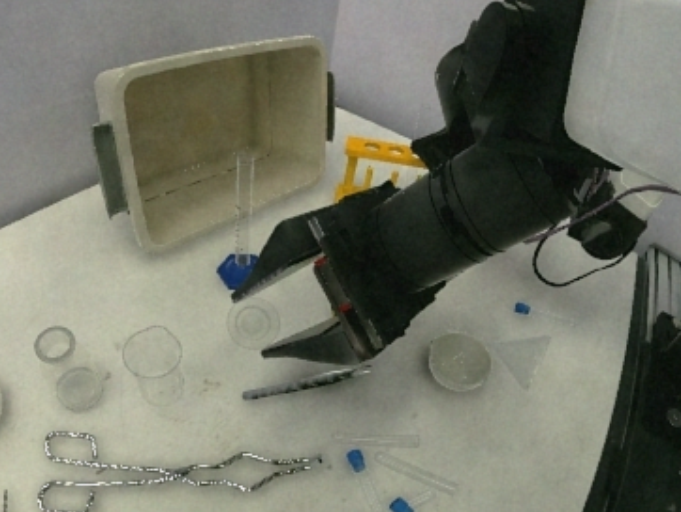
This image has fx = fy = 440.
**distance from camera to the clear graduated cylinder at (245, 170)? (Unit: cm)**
38.2 centimeters

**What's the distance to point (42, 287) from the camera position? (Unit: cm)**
40.5 centimeters

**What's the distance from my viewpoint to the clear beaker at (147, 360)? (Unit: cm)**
35.3 centimeters

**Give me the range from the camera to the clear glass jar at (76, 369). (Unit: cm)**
29.5 centimeters

